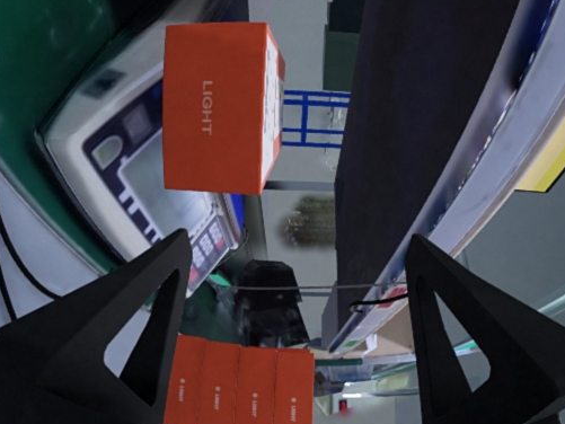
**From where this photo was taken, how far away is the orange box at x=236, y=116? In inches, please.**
6.4 in

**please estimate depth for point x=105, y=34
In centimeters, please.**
23.3 cm

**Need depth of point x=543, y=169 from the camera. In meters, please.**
0.519 m

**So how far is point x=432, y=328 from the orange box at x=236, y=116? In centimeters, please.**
13.3 cm

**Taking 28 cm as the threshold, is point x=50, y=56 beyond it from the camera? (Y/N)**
N

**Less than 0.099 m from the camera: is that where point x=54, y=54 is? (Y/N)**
N

